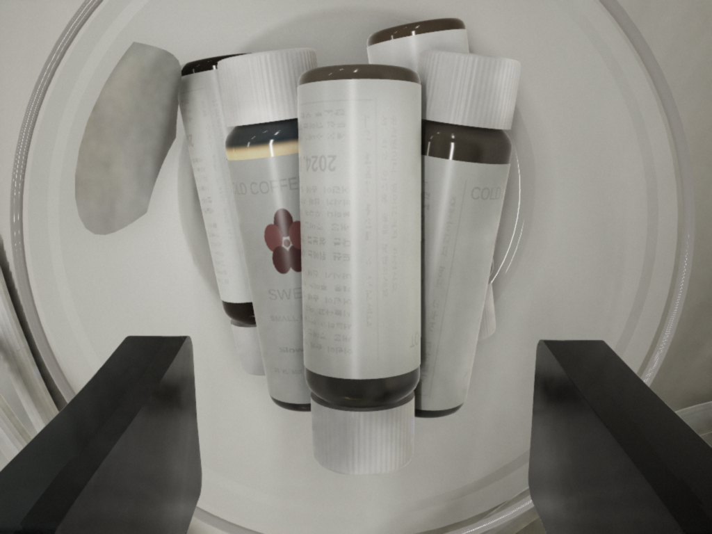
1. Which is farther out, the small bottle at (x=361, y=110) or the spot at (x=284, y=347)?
The spot at (x=284, y=347).
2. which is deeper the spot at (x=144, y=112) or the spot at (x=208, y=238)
The spot at (x=208, y=238).
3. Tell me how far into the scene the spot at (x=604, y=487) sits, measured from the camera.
Roughly 58 millimeters.
